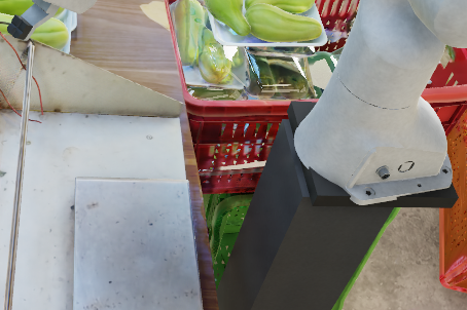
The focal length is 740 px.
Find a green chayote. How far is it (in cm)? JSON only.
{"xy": [219, 4], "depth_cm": 125.1}
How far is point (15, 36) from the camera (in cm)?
69.1
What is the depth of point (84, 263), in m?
0.802
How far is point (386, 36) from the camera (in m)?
0.838
